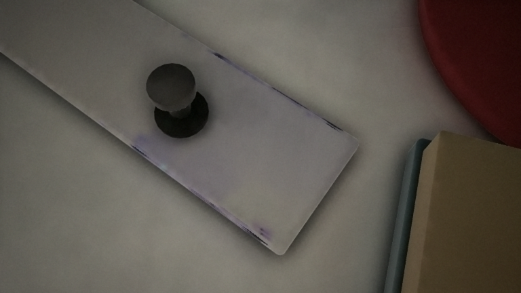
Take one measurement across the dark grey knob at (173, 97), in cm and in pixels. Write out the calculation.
Physical span ~ 2.7 cm
Opposite edges: (158, 66), (192, 135)
Apparent span = sqrt((192 - 158)**2 + (135 - 66)**2) = 77 px
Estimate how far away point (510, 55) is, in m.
0.163
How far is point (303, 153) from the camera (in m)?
0.150
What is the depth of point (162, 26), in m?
0.173
